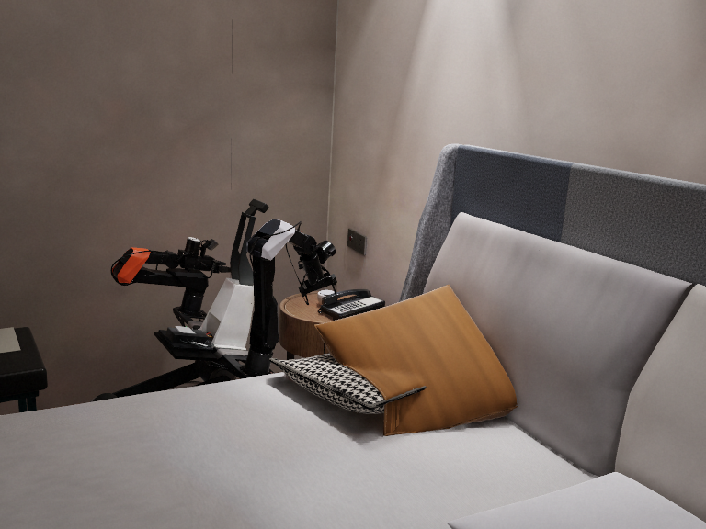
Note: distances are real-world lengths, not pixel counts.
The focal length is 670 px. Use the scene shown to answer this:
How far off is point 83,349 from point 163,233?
0.624 metres

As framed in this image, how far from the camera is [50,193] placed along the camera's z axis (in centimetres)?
275.9

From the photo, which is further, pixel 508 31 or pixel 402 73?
pixel 402 73

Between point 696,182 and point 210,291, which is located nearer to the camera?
point 696,182

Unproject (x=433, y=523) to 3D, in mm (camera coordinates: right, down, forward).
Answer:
(172, 552, 1430)

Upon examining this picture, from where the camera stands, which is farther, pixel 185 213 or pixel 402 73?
pixel 185 213

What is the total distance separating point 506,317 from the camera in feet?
6.217

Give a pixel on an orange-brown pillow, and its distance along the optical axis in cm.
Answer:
(384, 345), 190.5 cm

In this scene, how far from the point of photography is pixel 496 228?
79.72 inches

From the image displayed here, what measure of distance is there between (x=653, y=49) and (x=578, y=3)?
0.979 ft

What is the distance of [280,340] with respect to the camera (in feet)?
8.843

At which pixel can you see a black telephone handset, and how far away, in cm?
(363,293), 269.4 cm

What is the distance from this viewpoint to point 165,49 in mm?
2820

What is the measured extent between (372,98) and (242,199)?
0.774 meters

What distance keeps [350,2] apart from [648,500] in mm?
2432

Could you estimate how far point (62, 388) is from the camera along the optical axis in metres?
2.985

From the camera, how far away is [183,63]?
9.414 feet

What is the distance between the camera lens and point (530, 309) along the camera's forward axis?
1.822 meters

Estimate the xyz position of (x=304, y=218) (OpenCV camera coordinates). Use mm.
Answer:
(-239, -230, 3318)
